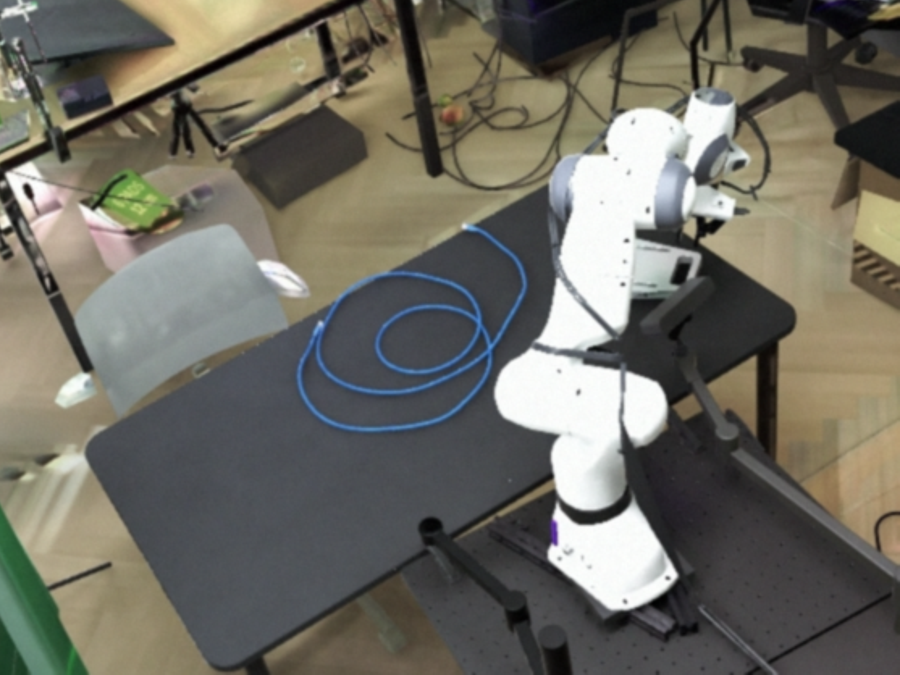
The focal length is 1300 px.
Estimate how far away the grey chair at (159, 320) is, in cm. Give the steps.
Physical span ≈ 50.2 cm
Edges: (90, 358), (271, 260)
Apparent span = √((271 − 90)² + (358 − 260)²) = 206 px
Depth = focal length × physical span / apparent span = 1300 × 50.2 / 206 = 316.8 cm
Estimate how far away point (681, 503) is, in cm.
223.6
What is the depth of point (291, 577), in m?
2.347
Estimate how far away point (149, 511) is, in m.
2.549
